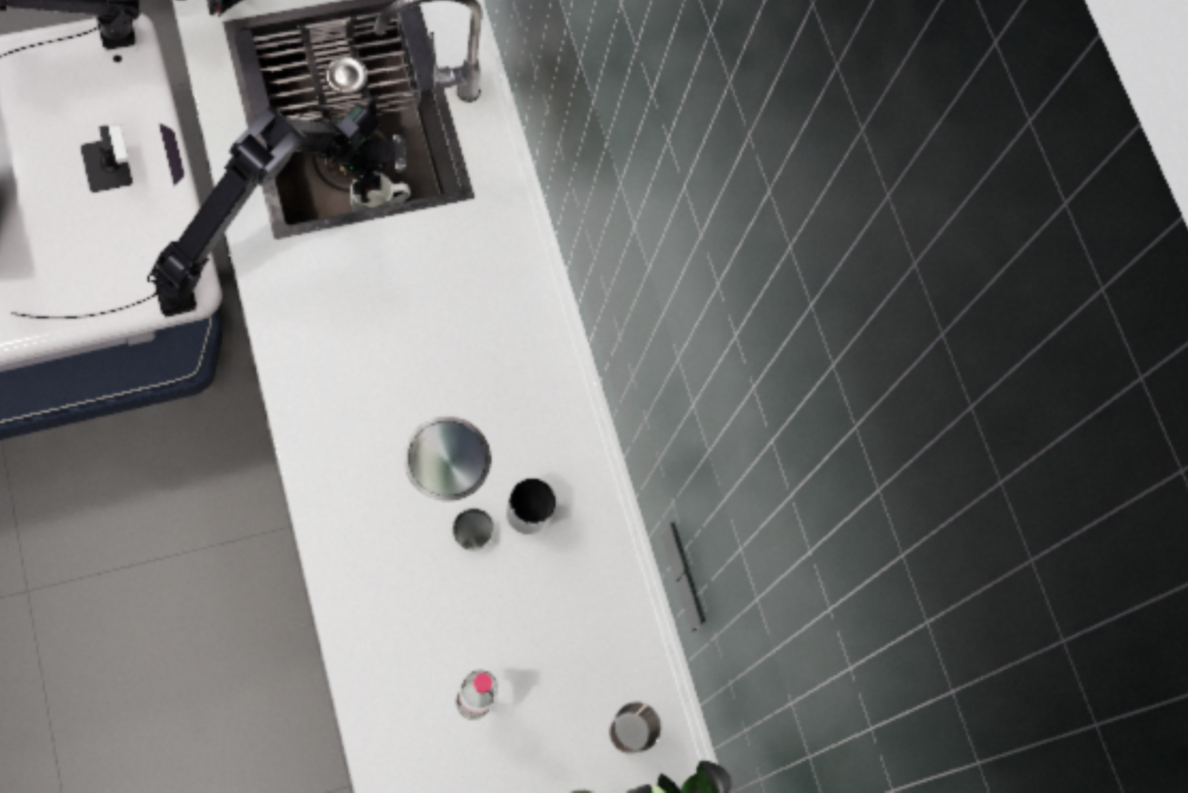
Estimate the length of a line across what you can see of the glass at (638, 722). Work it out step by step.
Real size: about 9.1 cm
Edges: (624, 752), (647, 705)
Size in pixels = sqrt((647 - 624)^2 + (752 - 705)^2) = 52 px
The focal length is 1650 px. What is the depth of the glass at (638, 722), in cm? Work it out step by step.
Depth = focal length * real size / size in pixels = 1650 * 9.1 / 52 = 288.8 cm
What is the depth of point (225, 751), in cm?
362.7
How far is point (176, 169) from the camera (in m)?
3.293
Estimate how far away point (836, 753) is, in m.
2.214
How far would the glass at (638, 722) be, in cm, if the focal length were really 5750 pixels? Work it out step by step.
Depth = focal length * real size / size in pixels = 5750 * 9.1 / 52 = 1006.2 cm
